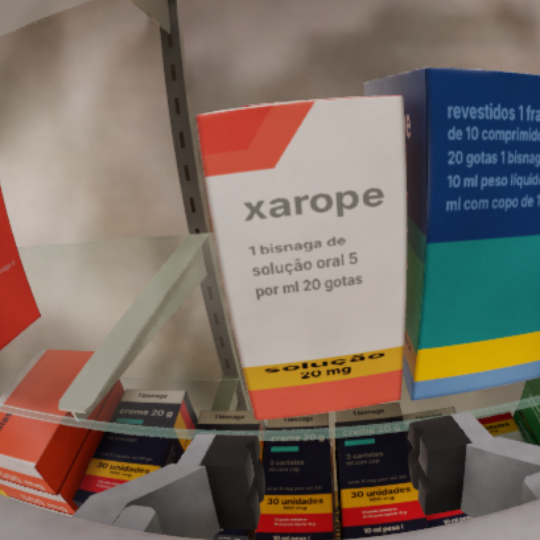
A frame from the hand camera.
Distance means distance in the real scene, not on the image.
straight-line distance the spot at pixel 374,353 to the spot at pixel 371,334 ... 9 millimeters
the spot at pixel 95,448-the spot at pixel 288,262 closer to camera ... the spot at pixel 288,262
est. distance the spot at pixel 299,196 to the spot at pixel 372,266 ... 34 millimeters
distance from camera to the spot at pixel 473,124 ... 98 millimeters
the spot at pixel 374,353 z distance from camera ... 136 millimeters
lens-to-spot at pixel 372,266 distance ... 121 millimeters
